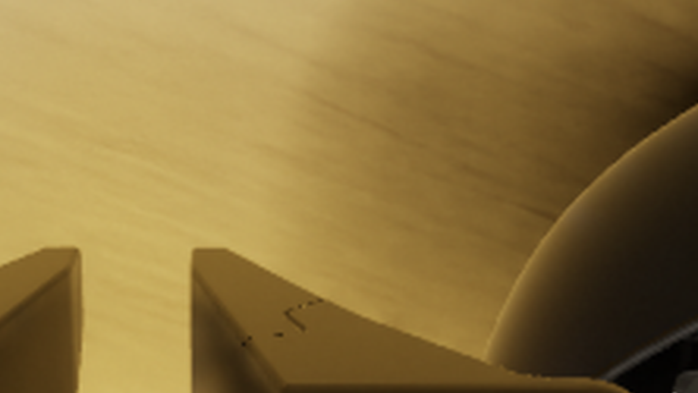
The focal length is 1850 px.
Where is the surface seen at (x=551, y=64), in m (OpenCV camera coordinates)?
(0.033, -0.022, 0.306)

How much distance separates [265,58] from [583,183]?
2.51 inches

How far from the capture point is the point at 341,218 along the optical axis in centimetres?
33.3

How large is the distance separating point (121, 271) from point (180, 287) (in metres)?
0.012

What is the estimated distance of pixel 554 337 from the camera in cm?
26.4

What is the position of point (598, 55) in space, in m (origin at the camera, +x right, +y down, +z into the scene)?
(0.041, -0.023, 0.305)

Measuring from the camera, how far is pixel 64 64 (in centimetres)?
30.2

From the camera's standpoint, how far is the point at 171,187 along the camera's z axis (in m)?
0.325

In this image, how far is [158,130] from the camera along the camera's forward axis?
31.4 centimetres

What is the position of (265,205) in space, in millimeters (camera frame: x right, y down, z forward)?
(-15, 2, 330)

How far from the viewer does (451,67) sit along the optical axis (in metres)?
0.306

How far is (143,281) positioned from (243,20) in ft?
0.225

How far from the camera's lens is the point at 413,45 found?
0.991 ft

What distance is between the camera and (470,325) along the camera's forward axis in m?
0.358

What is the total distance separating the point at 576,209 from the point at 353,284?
7.1cm

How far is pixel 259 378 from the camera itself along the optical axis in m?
0.148
